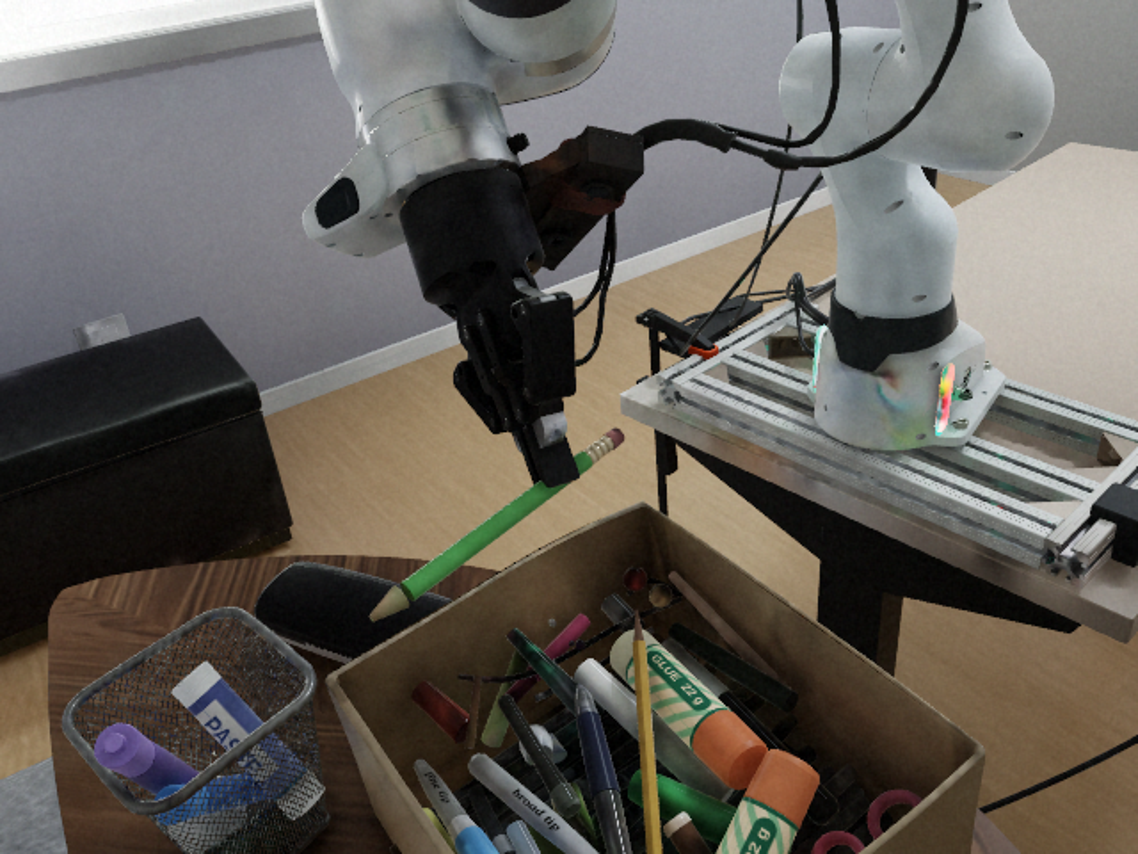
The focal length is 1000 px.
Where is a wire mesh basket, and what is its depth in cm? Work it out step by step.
Pixel: (310, 824)
Endpoints: (146, 647), (305, 847)
Size in pixels = sqrt((305 - 146)^2 + (847 - 647)^2) = 256 px
Actual size: about 13.3 cm
Distance from the camera = focal length * actual size / size in pixels = 1000 * 13.3 / 256 = 52.0 cm
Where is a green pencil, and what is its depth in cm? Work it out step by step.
Pixel: (443, 559)
Endpoints: (371, 619), (545, 486)
Size in pixels = sqrt((545 - 371)^2 + (619 - 486)^2) = 219 px
Actual size: about 11.9 cm
Distance from the camera = focal length * actual size / size in pixels = 1000 * 11.9 / 219 = 54.3 cm
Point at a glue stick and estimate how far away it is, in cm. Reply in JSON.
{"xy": [669, 682], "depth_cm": 48.9}
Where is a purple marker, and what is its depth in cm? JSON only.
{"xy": [153, 774], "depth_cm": 43.4}
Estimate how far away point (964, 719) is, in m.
1.701
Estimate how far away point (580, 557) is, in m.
0.558
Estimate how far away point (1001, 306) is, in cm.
134.2
